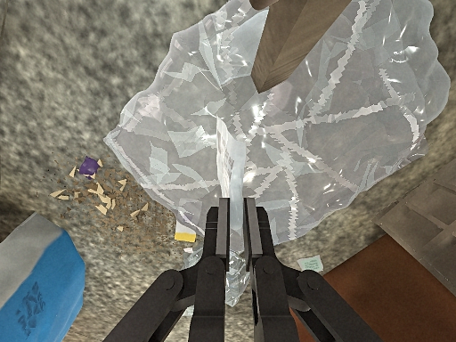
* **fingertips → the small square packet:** 341 millimeters.
